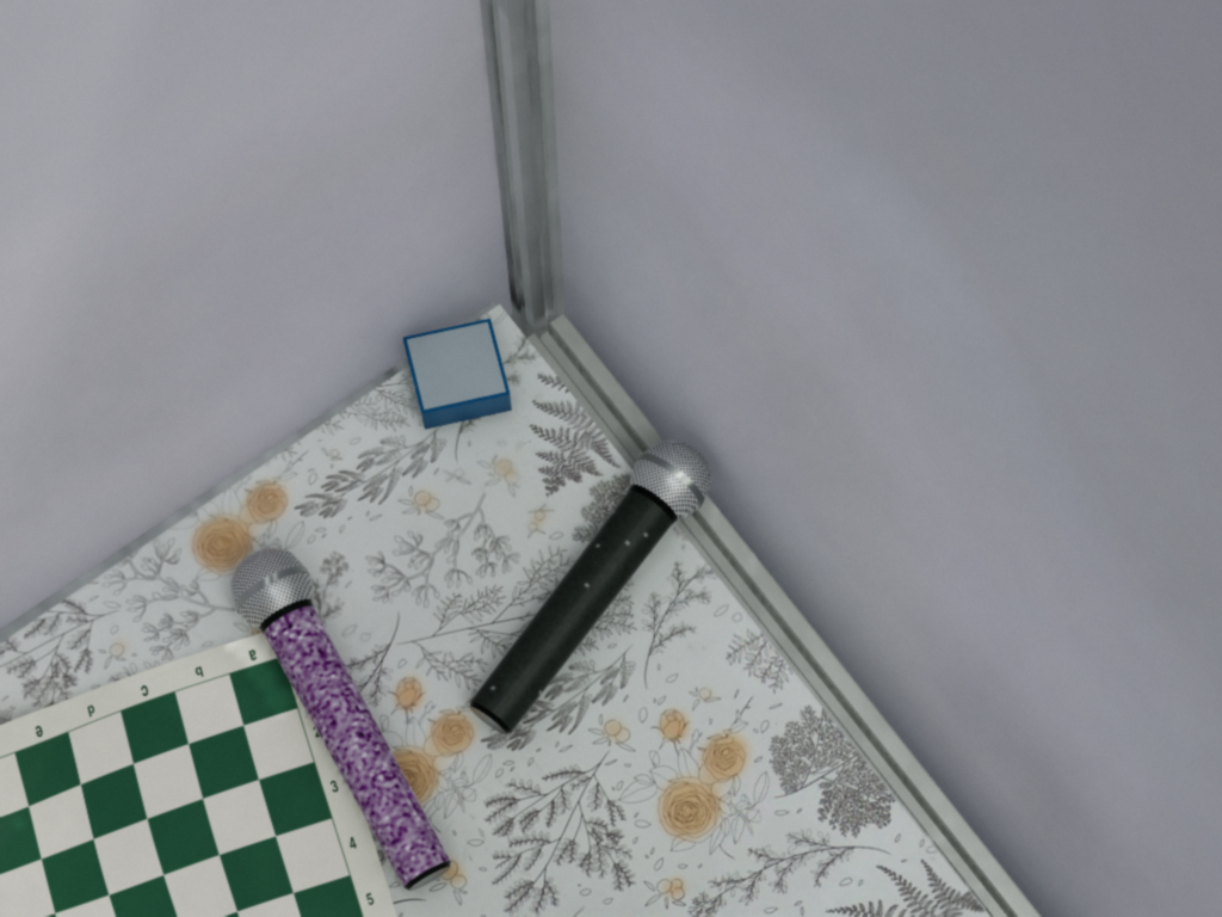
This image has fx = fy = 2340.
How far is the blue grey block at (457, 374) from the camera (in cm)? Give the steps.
Actual size: about 6.5 cm
Edge pixels: (447, 327), (468, 420)
Size in the image = sqrt((468 - 447)^2 + (420 - 327)^2) = 95 px
Depth = focal length * actual size / size in the image = 2340 * 6.5 / 95 = 160.1 cm
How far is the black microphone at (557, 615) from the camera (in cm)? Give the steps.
Actual size: about 22.9 cm
Edge pixels: (475, 715), (696, 449)
Size in the image = sqrt((696 - 475)^2 + (715 - 449)^2) = 346 px
Depth = focal length * actual size / size in the image = 2340 * 22.9 / 346 = 154.9 cm
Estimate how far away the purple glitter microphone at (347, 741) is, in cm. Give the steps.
Actual size: about 24.1 cm
Edge pixels: (253, 553), (420, 887)
Size in the image = sqrt((420 - 253)^2 + (887 - 553)^2) = 373 px
Depth = focal length * actual size / size in the image = 2340 * 24.1 / 373 = 151.2 cm
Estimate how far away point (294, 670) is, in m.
1.506
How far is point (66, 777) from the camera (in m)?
1.517
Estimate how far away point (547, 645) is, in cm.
151.5
